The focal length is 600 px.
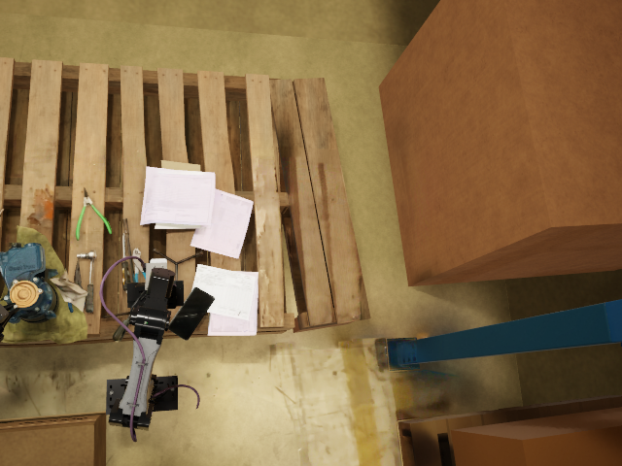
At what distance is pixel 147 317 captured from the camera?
1346 mm

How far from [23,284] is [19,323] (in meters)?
0.213

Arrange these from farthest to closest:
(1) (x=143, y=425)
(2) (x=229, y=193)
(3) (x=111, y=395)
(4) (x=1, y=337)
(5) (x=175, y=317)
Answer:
(2) (x=229, y=193), (5) (x=175, y=317), (3) (x=111, y=395), (4) (x=1, y=337), (1) (x=143, y=425)

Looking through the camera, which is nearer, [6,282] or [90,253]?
[6,282]

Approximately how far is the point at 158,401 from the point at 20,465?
0.393 metres

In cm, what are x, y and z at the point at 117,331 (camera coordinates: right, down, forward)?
(-59.7, 30.4, 183.4)

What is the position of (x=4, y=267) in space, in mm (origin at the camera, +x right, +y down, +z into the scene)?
(-850, 96, 1651)

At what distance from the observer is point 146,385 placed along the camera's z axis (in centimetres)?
135.5

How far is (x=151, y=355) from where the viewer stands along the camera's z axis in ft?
4.438

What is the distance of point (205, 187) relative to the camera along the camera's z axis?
2.013 meters

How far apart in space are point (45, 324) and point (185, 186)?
608 mm

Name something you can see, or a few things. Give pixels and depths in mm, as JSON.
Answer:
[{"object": "green handled pliers", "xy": [86, 202], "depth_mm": 1928}, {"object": "blue pump", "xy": [11, 262], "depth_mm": 1654}, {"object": "tan cover plate", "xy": [26, 288], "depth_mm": 1649}, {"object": "black smartphone", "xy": [198, 298], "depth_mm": 1935}]

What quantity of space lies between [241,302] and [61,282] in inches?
21.98

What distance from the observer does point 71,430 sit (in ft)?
5.449

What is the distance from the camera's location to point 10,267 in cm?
165.0

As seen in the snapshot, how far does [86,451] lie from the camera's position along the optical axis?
1.656 m

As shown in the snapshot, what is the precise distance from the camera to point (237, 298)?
197.2 cm

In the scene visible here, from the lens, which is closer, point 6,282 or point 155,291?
point 155,291
